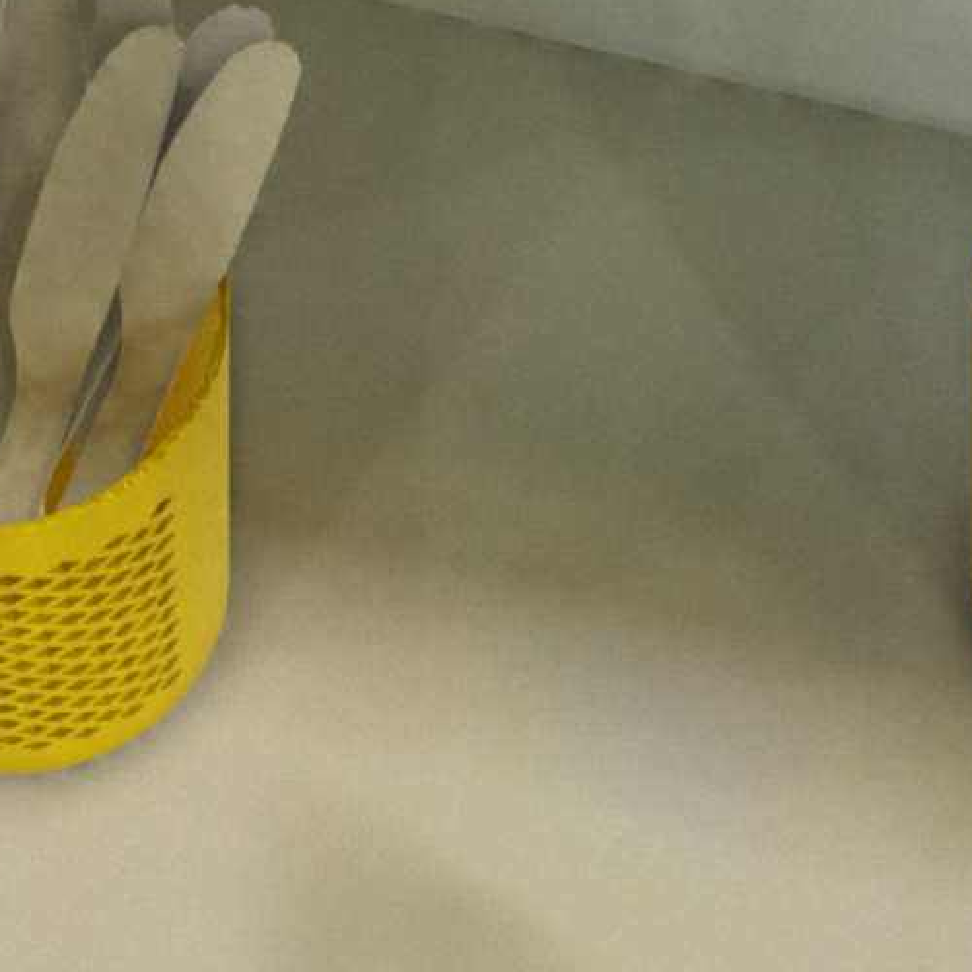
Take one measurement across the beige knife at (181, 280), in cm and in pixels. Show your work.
Real span ≈ 1.8 cm
Opposite edges: (126, 259), (215, 294)
Apparent span = √((215 − 126)² + (294 − 259)²) = 96 px
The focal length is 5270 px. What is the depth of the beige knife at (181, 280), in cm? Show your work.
Distance = focal length × real span ÷ apparent span = 5270 × 1.8 ÷ 96 = 98.8 cm
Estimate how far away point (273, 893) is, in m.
1.021
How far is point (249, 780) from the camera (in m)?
1.034
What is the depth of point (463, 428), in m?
1.077
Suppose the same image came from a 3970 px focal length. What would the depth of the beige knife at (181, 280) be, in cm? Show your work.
Distance = focal length × real span ÷ apparent span = 3970 × 1.8 ÷ 96 = 74.4 cm
